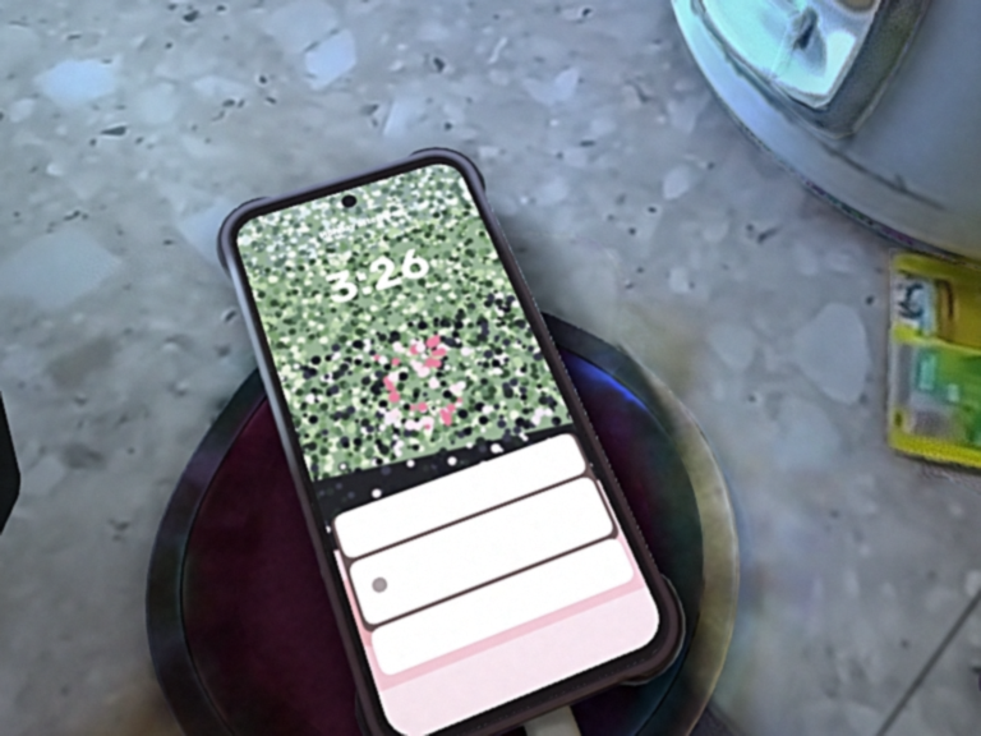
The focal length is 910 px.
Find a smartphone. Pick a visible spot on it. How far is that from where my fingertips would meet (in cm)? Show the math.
Where the fingertips would meet: pixel (508, 425), depth ~ 9.1 cm
Smartphone: pixel (437, 608), depth ~ 22.8 cm
Ahead = object depth - fingertip depth = 22.8 - 9.1 = 13.7 cm
Right of the fingertips ~ -1.5 cm
Down from the fingertips ~ 5.5 cm
Distance = sqrt(ahead**2 + right**2 + down**2) = sqrt(13.7**2 + (-1.5)**2 + 5.5**2) = 14.8 cm
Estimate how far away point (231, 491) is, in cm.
25.0
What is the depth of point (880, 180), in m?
0.26
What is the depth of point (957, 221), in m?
0.26
